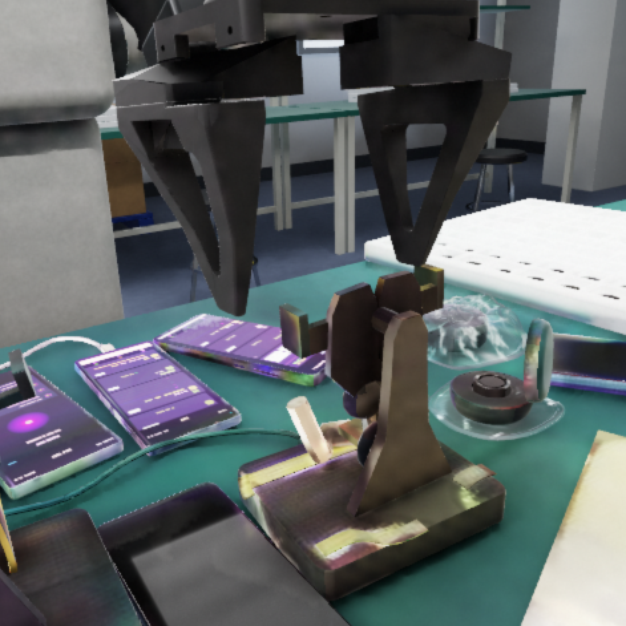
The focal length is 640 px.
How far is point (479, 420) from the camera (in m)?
0.423
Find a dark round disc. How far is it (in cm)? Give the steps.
Location: (538, 387)
Edge pixels: (465, 415), (552, 350)
Apparent size = sqrt((552 - 465)^2 + (415 - 350)^2) = 109 px
Real size ≈ 7.0 cm
Distance = focal length * real size / apparent size = 640 * 7.0 / 109 = 41.1 cm
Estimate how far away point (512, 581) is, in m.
0.299
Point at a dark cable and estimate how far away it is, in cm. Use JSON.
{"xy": [23, 509], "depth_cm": 35.0}
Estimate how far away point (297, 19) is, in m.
0.196
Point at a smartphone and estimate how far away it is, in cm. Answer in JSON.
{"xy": [182, 400], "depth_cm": 45.6}
